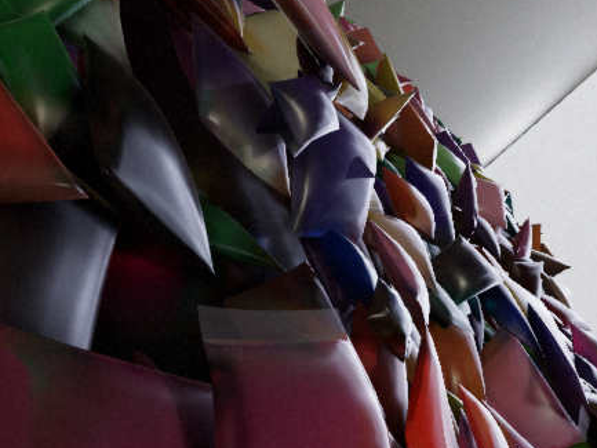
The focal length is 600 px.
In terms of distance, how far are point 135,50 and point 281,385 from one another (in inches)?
6.06

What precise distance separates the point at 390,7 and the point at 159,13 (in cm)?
95.8

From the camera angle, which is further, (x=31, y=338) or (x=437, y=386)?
(x=437, y=386)

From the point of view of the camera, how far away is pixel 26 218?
0.14m

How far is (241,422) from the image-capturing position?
13.7cm

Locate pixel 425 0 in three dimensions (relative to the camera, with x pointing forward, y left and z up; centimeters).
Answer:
(119.6, -25.6, 45.0)

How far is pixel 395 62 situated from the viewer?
132.6 cm

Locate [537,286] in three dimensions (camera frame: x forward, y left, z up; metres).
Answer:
(0.495, -0.197, -0.051)

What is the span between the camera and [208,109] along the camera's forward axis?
7.53 inches

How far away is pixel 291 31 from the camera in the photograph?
29.1 centimetres

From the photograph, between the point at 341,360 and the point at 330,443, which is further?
the point at 341,360

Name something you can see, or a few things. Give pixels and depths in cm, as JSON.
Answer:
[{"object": "small magenta bag", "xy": [275, 367], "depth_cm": 15.2}, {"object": "small black bag", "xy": [127, 159], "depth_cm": 15.8}]

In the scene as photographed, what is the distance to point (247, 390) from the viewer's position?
0.466 feet

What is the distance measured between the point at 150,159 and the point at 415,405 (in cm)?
11.3

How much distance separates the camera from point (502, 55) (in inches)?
65.70

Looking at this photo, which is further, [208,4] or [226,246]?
[208,4]

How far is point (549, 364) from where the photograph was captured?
13.19 inches

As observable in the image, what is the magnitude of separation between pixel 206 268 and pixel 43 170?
0.215 ft
